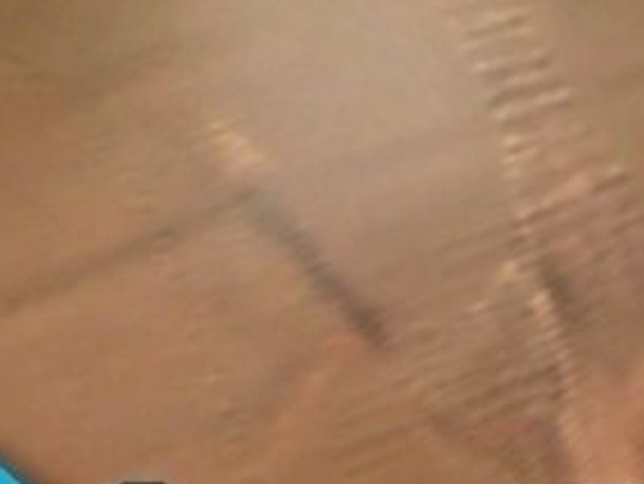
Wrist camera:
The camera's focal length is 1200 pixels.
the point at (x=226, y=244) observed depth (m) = 0.245
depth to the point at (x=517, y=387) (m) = 0.240
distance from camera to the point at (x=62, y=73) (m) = 0.251
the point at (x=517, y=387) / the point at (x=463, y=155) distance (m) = 0.049
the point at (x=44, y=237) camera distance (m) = 0.245
